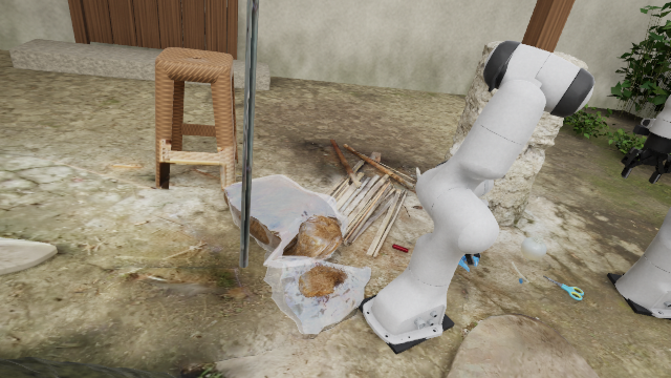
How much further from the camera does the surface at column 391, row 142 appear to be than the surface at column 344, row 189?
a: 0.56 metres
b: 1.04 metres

a

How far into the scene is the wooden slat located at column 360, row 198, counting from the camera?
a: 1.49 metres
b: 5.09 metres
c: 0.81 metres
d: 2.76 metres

a

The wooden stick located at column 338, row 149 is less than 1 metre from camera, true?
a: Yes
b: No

b

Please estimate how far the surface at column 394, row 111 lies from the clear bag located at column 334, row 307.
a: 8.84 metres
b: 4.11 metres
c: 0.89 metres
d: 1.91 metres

d

